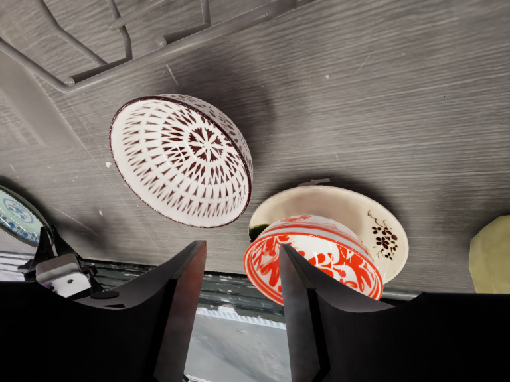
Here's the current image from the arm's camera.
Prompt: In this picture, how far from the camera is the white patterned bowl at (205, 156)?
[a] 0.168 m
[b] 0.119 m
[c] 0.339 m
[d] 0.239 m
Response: d

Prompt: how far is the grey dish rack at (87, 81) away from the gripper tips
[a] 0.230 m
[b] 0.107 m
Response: b

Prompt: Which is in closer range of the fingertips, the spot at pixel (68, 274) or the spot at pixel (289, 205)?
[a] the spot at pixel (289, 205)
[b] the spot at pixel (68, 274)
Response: a

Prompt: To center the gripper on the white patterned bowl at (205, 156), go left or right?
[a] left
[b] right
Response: a

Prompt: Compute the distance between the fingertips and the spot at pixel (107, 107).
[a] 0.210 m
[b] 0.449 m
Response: a

